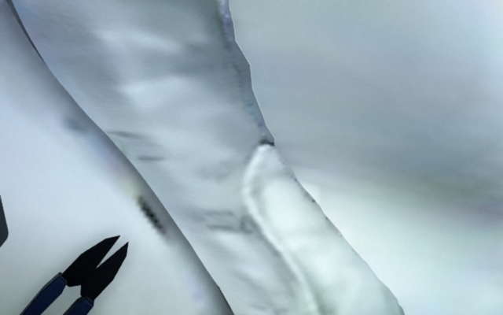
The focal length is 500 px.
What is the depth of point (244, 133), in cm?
24.1
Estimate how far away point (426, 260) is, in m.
0.28
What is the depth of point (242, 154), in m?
0.25
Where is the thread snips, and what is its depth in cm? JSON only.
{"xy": [45, 297], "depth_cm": 27.4}
